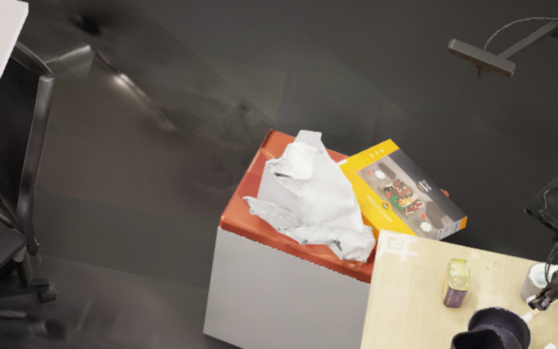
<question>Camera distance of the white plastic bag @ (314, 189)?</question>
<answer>4.20 m</answer>
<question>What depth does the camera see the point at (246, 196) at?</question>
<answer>4.26 m</answer>
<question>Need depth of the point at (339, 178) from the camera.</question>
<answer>4.24 m</answer>
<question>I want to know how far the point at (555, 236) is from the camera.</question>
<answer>4.30 m</answer>
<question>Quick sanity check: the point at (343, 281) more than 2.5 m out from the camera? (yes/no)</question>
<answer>yes</answer>
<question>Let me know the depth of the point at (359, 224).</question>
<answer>4.32 m</answer>
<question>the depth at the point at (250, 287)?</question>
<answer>4.55 m</answer>
